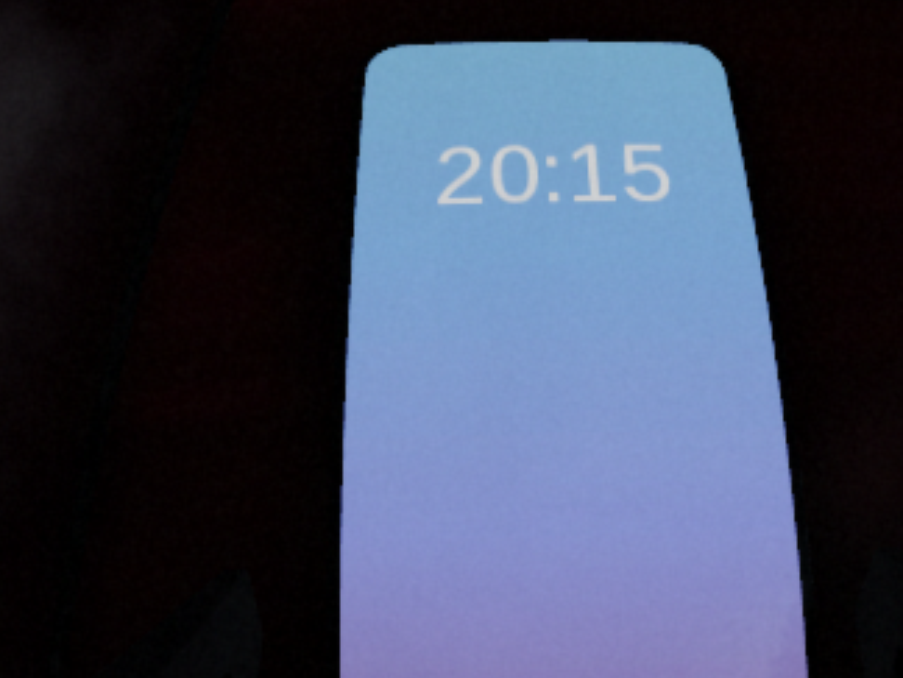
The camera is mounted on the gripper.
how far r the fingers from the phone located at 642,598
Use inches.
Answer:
0.6
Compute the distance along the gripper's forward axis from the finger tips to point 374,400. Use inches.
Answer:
1.2
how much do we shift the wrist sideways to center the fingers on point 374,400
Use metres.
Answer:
left by 0.029
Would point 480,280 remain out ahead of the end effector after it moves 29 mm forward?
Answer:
yes
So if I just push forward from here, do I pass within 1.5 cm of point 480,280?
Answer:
no
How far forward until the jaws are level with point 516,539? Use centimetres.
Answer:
1.3
